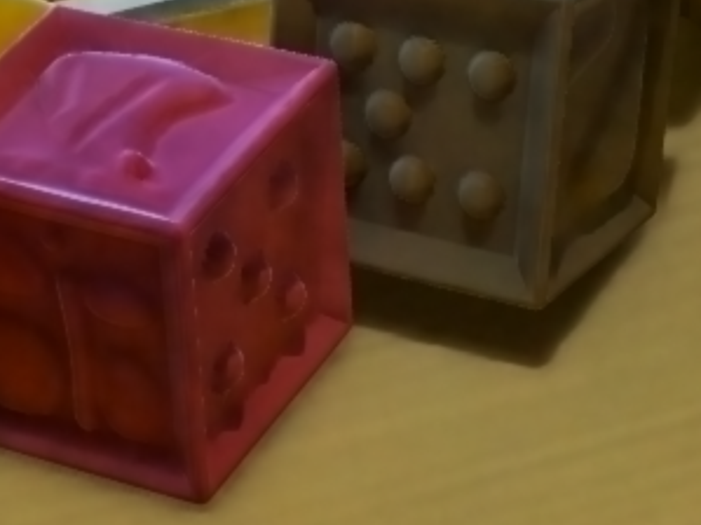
Relative to the camera, the magenta block seen at (193, 303) sits at a depth of 47.0cm.
Seen from the camera, the gray brown block seen at (488, 33) lies at a depth of 50.4cm.
The distance of the gray brown block seen at (488, 33) from the magenta block seen at (193, 303) is about 7.2cm.
Pixel (404, 439) is at a depth of 50.5cm.
A string stretched from pixel (627, 502) to pixel (413, 193) would measure 6.6cm.
From the lens, pixel (526, 444) is about 50.2cm away.
Pixel (526, 444) and pixel (404, 439) are 2.0cm apart.
